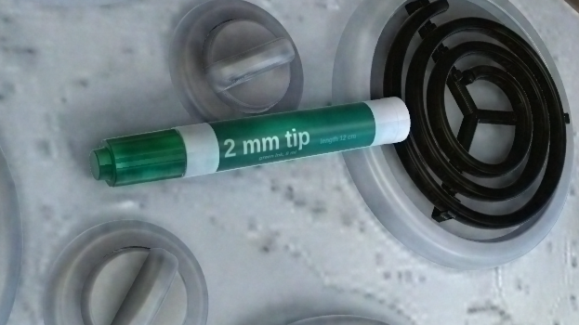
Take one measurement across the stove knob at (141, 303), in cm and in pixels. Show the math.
True size ~ 3.4 cm
Endpoints: (80, 303), (188, 303)
Size in pixels = 188 - 80 = 108 px
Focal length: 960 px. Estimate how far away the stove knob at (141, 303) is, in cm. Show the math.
Depth = focal length * true size / size in pixels = 960 * 3.4 / 108 = 30.2 cm
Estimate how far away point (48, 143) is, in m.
0.30
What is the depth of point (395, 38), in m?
0.39
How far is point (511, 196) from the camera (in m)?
0.41
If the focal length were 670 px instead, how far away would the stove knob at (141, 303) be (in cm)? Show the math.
Depth = focal length * true size / size in pixels = 670 * 3.4 / 108 = 21.1 cm
